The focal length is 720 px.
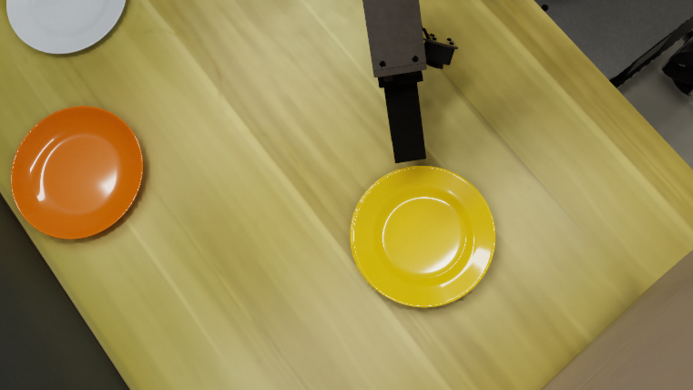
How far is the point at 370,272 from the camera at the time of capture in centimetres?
73.3

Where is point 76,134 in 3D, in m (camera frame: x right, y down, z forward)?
(-0.300, -0.067, 0.806)

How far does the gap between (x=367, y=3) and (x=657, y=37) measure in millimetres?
828

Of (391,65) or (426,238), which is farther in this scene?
(426,238)

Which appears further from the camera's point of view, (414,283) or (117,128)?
(117,128)

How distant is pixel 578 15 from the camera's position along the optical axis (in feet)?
4.049

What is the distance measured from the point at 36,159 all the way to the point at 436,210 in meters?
0.443

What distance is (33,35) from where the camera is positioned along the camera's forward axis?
831 mm

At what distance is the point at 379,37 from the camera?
0.578m

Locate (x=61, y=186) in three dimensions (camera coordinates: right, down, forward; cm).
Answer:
(-31.3, -0.9, 79.5)

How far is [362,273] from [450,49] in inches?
9.44

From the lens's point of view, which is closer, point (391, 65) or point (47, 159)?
point (391, 65)

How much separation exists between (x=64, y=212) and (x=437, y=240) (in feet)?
1.326

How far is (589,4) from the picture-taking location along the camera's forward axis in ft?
4.056

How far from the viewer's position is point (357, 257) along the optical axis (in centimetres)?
73.7

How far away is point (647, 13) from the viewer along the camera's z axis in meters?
1.224

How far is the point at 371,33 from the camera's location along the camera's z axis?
577mm
